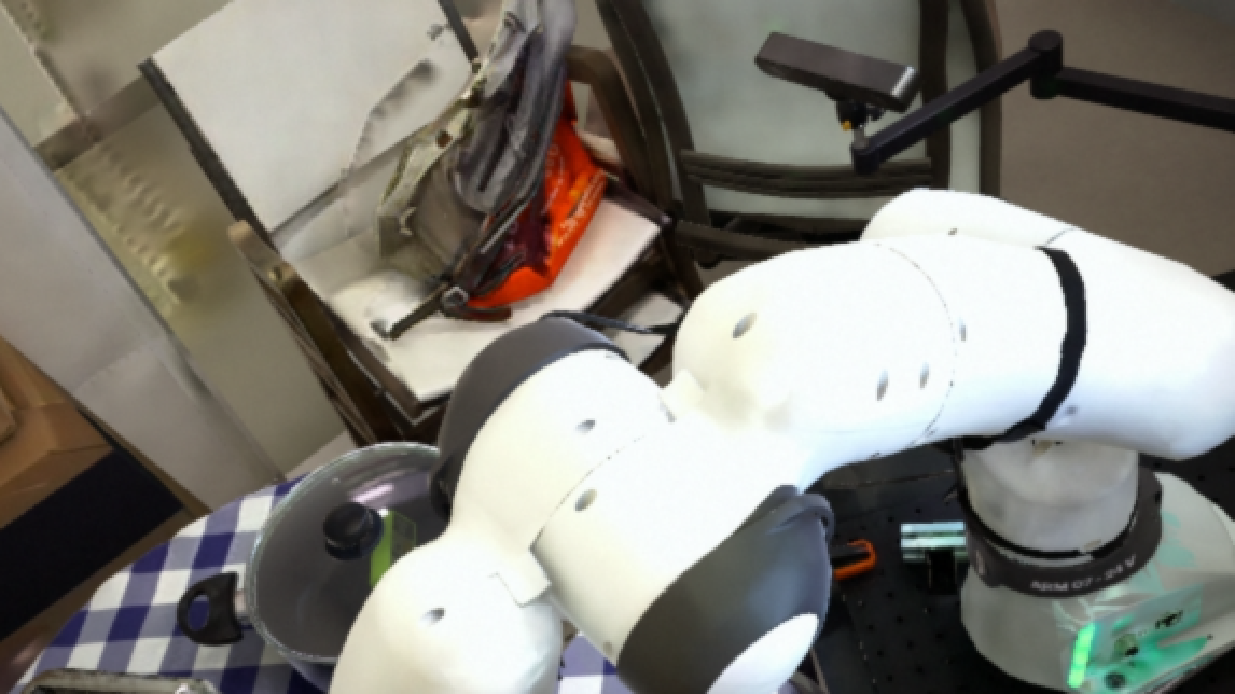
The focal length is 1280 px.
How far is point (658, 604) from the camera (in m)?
0.544
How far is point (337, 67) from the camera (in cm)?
195.5
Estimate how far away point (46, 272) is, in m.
1.947
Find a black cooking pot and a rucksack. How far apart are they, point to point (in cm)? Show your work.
Black cooking pot: pixel (220, 608), depth ≈ 122.4 cm
Rucksack: pixel (414, 220), depth ≈ 180.8 cm
Difference across the image ≈ 48.3 cm
Depth difference = 180.8 - 122.4 = 58.4 cm
Distance = √(difference across the image² + depth difference²) = √(48.3² + 58.4²) = 75.8 cm
